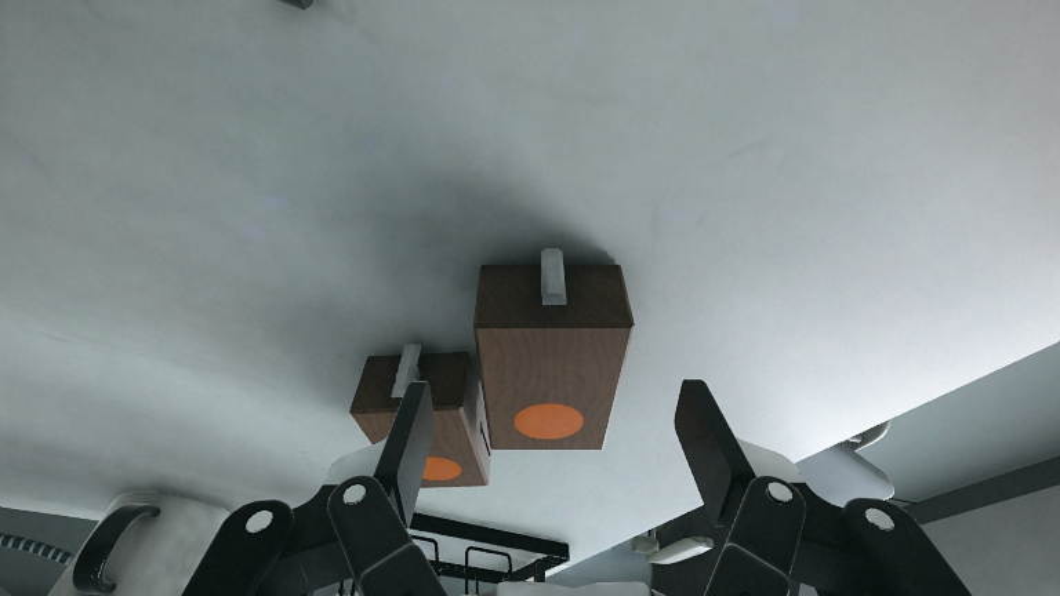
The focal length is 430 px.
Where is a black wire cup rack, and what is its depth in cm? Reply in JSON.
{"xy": [447, 527], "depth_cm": 36.3}
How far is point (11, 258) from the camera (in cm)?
17.0
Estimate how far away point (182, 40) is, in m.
0.117
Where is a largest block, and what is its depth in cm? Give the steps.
Pixel: (537, 385)
Edge pixels: (476, 349), (629, 349)
Size in the image = 629 − 476 = 153 px
Actual size ≈ 5.5 cm
Distance = focal length × actual size ÷ size in the image = 430 × 5.5 ÷ 153 = 15.5 cm
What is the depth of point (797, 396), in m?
0.239
